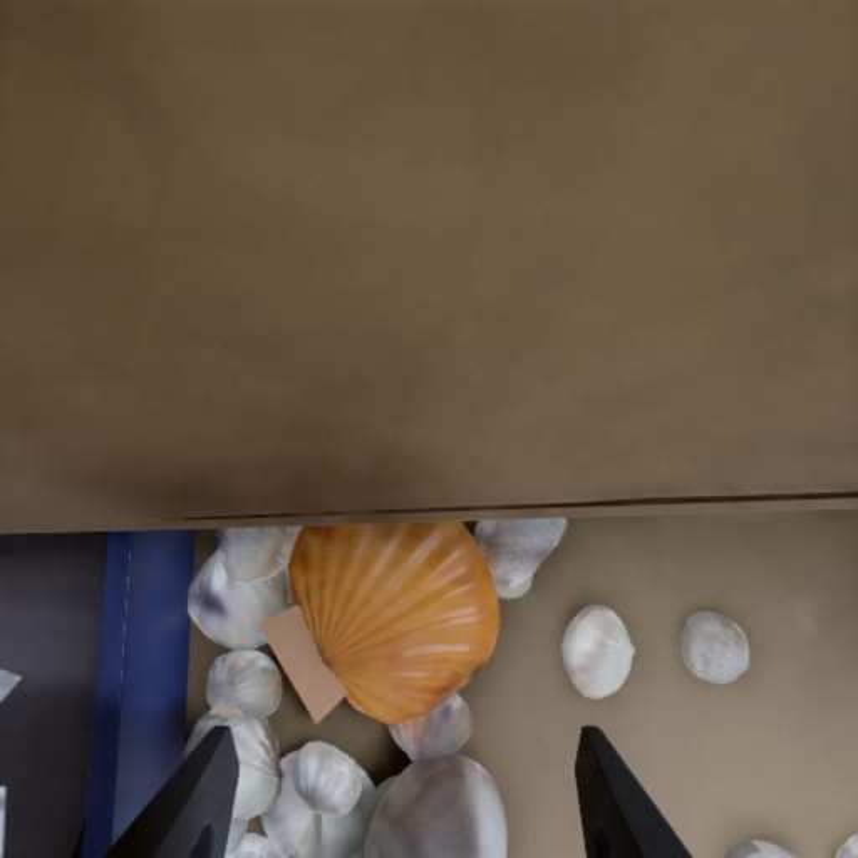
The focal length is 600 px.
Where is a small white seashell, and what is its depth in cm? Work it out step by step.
Location: (706, 647)
Endpoints: (714, 613), (714, 682)
Size in pixels = 682 - 613 = 69 px
Actual size ≈ 1.9 cm
Depth = focal length × actual size / size in pixels = 600 × 1.9 / 69 = 16.5 cm
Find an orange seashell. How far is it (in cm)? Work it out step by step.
Location: (369, 625)
Endpoints: (259, 627), (499, 619)
Size in pixels = √((499 - 259)² + (627 - 619)²) = 240 px
Actual size ≈ 6.6 cm
Depth = focal length × actual size / size in pixels = 600 × 6.6 / 240 = 16.5 cm
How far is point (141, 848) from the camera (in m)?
0.09
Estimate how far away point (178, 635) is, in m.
0.17
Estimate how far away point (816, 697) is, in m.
0.18
